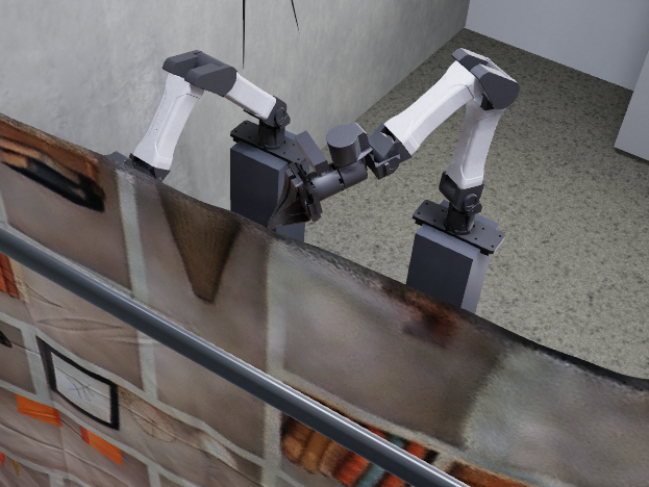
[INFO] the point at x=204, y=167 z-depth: 2.89 meters
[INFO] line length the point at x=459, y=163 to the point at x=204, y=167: 1.25 meters
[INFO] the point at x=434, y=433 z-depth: 0.77 meters
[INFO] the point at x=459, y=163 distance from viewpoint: 1.83 meters
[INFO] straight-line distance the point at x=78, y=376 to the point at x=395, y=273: 2.15 meters
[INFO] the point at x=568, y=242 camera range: 3.28 meters
